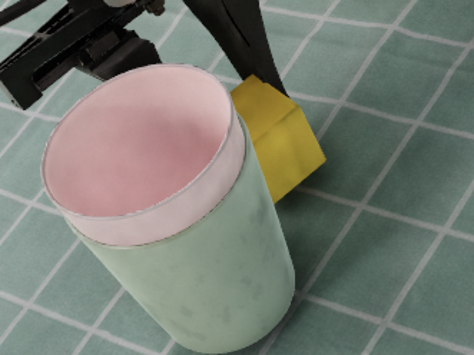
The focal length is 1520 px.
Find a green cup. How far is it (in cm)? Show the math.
Pixel: (215, 278)
Edge pixels: (132, 296), (274, 209)
Apparent size = √((274 − 132)² + (296 − 209)²) = 167 px
Actual size ≈ 6.3 cm
Depth = focal length × actual size / apparent size = 1520 × 6.3 / 167 = 57.3 cm
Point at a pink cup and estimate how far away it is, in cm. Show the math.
Pixel: (118, 163)
Edge pixels: (52, 201), (235, 110)
Apparent size = √((235 − 52)² + (201 − 110)²) = 204 px
Actual size ≈ 7.5 cm
Depth = focal length × actual size / apparent size = 1520 × 7.5 / 204 = 55.9 cm
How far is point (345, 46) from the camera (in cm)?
69.7
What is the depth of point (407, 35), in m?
0.686
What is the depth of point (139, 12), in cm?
63.2
